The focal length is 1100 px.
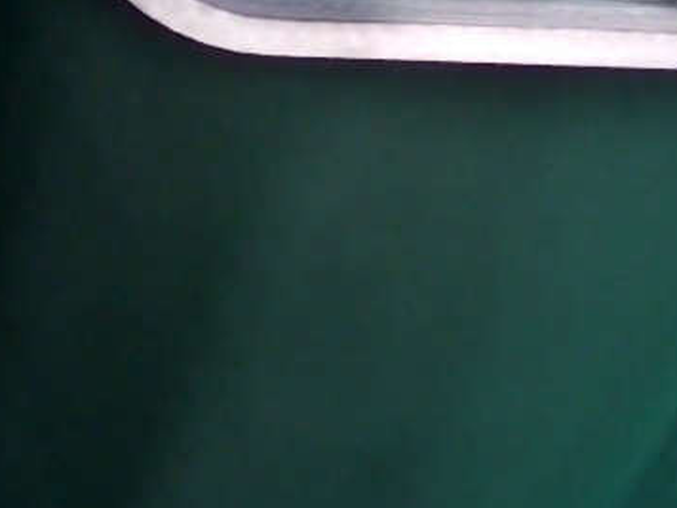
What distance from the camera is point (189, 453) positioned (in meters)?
0.194

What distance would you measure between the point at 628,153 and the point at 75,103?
85 millimetres

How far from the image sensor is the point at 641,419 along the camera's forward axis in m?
0.192

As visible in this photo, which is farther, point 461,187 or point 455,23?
point 461,187

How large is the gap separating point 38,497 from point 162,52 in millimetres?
87

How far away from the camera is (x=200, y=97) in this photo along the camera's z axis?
0.167m

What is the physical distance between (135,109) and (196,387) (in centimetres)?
5.0

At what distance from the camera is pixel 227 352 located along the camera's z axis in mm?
185

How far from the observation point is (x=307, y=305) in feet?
0.596

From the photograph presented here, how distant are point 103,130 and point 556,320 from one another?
0.080 metres

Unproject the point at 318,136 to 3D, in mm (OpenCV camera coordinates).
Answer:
(-3, -18, 169)

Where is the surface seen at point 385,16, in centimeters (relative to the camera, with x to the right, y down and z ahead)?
(0.6, -3.1, 14.4)

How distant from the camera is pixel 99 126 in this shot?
6.62 inches

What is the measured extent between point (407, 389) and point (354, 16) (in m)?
0.071

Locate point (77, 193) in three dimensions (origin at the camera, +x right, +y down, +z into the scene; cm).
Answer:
(-4.2, -1.0, 17.3)

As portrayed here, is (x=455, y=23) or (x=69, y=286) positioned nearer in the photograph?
(x=455, y=23)

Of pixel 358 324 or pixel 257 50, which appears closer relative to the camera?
pixel 257 50

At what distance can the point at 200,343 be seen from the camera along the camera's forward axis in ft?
0.606

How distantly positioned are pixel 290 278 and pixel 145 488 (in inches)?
1.97

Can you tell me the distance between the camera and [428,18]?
144 millimetres

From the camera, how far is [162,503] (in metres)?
0.199
